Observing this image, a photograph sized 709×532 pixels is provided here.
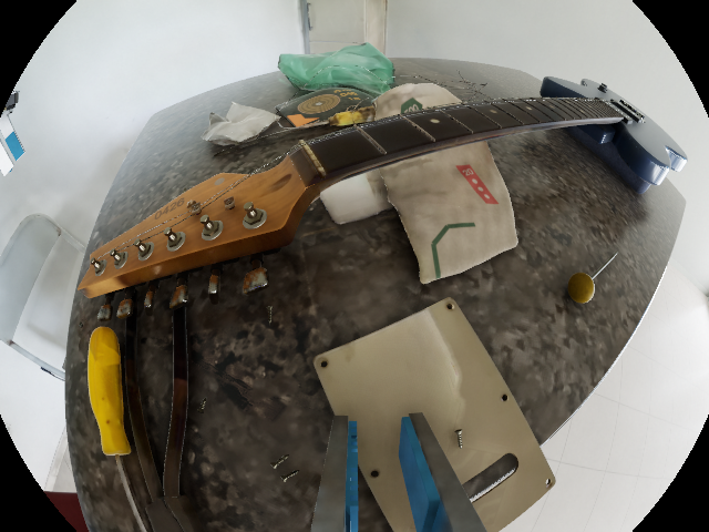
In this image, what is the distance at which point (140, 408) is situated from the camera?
107 millimetres

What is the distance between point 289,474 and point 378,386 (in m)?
0.065

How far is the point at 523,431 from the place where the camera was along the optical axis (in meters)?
0.104

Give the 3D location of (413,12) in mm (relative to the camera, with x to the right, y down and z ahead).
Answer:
(344, -1470, 1009)

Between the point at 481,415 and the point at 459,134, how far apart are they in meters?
0.161

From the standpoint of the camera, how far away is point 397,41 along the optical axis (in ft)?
3.962

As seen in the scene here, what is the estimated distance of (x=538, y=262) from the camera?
0.170 metres

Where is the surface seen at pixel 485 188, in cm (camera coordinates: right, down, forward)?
(11.1, -6.5, 19.8)

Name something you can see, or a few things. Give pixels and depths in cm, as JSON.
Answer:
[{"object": "guitar", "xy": [265, 211], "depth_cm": 13.3}, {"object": "folding chair", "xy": [58, 228], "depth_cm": 41.4}, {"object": "yellow screwdriver", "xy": [346, 118], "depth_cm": 27.0}]

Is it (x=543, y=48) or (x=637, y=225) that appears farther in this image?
(x=543, y=48)

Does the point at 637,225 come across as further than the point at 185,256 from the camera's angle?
Yes

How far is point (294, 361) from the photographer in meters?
0.135

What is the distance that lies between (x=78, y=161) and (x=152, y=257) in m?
0.951

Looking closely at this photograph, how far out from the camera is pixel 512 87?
1.520 ft

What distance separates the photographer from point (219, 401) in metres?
0.120

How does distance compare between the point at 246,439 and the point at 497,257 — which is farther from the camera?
the point at 497,257

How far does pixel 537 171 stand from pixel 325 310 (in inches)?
11.06

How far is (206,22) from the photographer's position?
2.104ft
